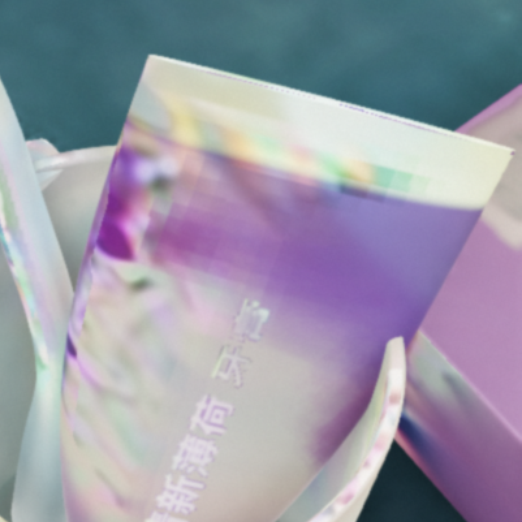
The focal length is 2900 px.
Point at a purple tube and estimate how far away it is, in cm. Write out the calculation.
Pixel: (205, 274)
Endpoints: (75, 290), (378, 377)
Size in the image = sqrt((378 - 75)^2 + (377 - 290)^2) = 315 px
Actual size: about 5.3 cm
Distance = focal length * actual size / size in the image = 2900 * 5.3 / 315 = 48.8 cm
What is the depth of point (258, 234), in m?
0.467
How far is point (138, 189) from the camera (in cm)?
46.4
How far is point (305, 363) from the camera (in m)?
0.482
